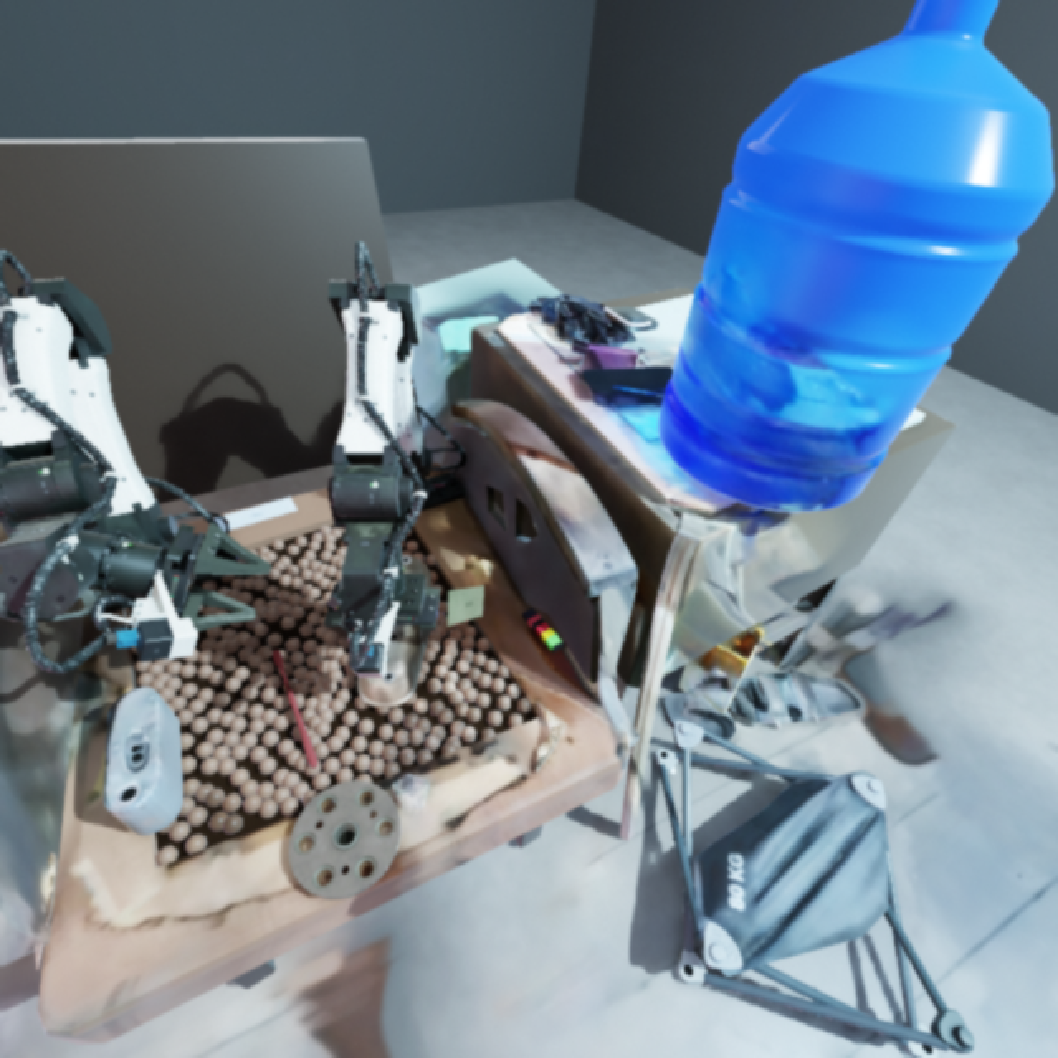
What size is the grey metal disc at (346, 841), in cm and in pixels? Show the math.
True size ≈ 11.7 cm
Endpoints: (308, 803), (381, 876)
Size in the image = √((381 - 308)² + (876 - 803)²) = 103 px
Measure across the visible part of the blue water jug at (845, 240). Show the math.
True size ≈ 26.1 cm
Endpoints: (732, 167), (970, 320)
Size in the image = √((970 - 732)² + (320 - 167)²) = 283 px
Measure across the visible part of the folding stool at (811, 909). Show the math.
True size ≈ 38.8 cm
Endpoints: (781, 1005), (856, 772)
Size in the image = √((856 - 781)² + (1005 - 772)²) = 245 px
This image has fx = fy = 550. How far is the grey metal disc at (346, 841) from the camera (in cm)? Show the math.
Distance = focal length × true size / size in the image = 550 × 11.7 / 103 = 62.5 cm
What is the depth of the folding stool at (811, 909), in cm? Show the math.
Distance = focal length × true size / size in the image = 550 × 38.8 / 245 = 87.1 cm
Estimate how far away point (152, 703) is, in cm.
63.4
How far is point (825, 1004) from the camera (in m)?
0.819
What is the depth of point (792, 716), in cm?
120.9
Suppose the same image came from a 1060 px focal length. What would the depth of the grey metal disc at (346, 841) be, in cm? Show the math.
Distance = focal length × true size / size in the image = 1060 × 11.7 / 103 = 120.4 cm
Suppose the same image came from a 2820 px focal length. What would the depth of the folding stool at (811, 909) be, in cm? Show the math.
Distance = focal length × true size / size in the image = 2820 × 38.8 / 245 = 446.6 cm
